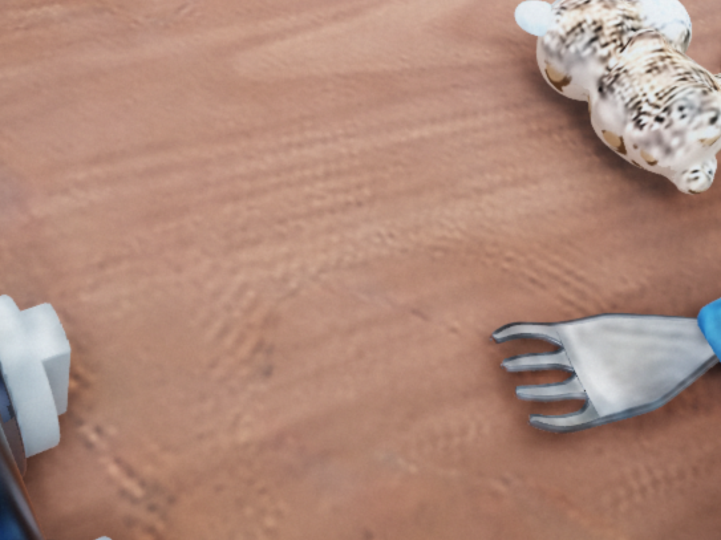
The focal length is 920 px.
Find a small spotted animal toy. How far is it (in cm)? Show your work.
Position in the image: (639, 110)
Edge pixels: (593, 127), (684, 8)
Size in pixels = √((684 - 593)² + (127 - 8)²) = 150 px
Real size ≈ 3.9 cm
Distance = focal length · real size / size in pixels = 920 · 3.9 / 150 = 23.9 cm
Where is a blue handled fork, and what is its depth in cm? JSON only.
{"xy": [652, 374], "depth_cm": 20.3}
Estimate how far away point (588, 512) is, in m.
0.185
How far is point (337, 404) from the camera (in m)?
0.190
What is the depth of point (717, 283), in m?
0.231
